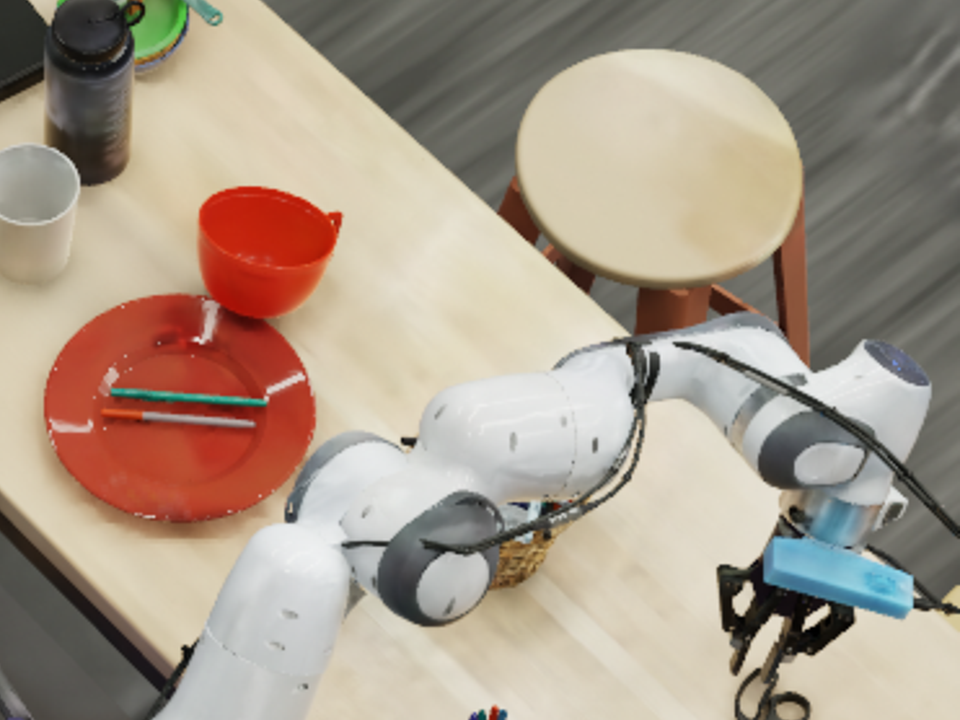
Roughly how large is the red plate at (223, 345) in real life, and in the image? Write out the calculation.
Physical size ≈ 26.5 cm
Edges: (43, 407), (315, 407)
Size in the image = 315 - 43 = 272 px
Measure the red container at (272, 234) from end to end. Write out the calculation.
Physical size ≈ 12.9 cm
Edges: (196, 236), (325, 268)
Size in the image = √((325 - 196)² + (268 - 236)²) = 133 px
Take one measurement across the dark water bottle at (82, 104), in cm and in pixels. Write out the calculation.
Physical size ≈ 8.7 cm
Edges: (44, 104), (131, 104)
Size in the image = 131 - 44 = 87 px
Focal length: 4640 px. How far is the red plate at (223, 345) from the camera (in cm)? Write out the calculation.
Depth = focal length × physical size / size in the image = 4640 × 26.5 / 272 = 452.1 cm
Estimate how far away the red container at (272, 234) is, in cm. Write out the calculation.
Depth = focal length × physical size / size in the image = 4640 × 12.9 / 133 = 450.0 cm
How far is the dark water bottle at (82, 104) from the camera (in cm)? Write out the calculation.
Depth = focal length × physical size / size in the image = 4640 × 8.7 / 87 = 464.0 cm
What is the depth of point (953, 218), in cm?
585.1
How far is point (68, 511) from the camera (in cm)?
448.1
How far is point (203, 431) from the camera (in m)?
4.530
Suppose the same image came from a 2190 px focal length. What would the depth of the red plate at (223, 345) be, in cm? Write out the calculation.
Depth = focal length × physical size / size in the image = 2190 × 26.5 / 272 = 213.4 cm
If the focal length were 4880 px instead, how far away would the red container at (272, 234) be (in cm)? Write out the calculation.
Depth = focal length × physical size / size in the image = 4880 × 12.9 / 133 = 473.3 cm
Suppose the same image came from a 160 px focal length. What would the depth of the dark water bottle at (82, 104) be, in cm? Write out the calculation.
Depth = focal length × physical size / size in the image = 160 × 8.7 / 87 = 16.0 cm
